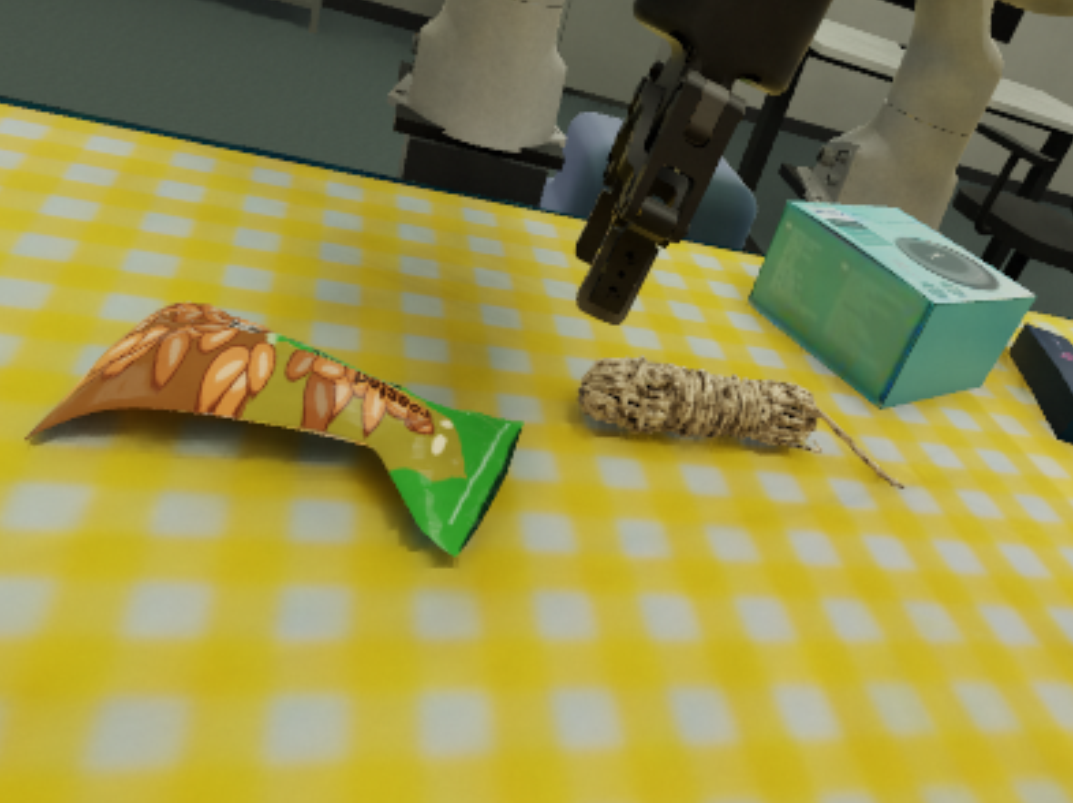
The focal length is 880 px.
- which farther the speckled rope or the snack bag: the speckled rope
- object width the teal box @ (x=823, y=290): 22.5 centimetres
